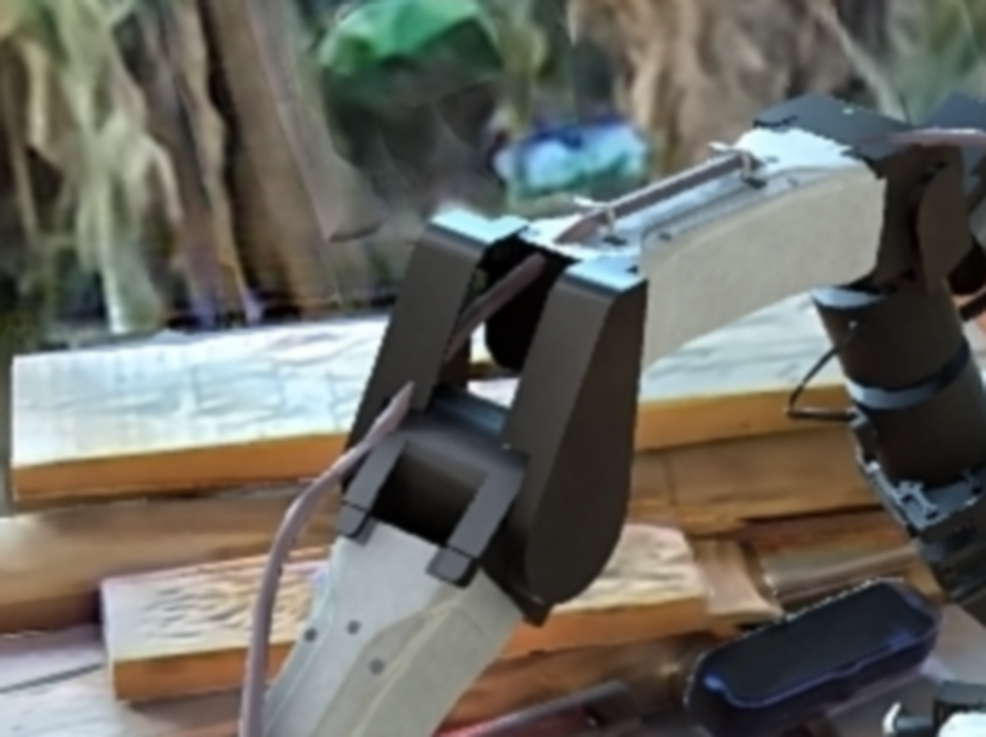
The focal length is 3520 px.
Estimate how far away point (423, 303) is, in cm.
131.3
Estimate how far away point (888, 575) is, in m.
1.672
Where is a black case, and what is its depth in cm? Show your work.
Location: (844, 655)
Endpoints: (691, 714), (939, 607)
Apparent size = sqrt((939 - 691)^2 + (714 - 607)^2) = 270 px
True size ≈ 12.7 cm
Depth = focal length * true size / apparent size = 3520 * 12.7 / 270 = 165.6 cm
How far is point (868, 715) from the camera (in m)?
1.607
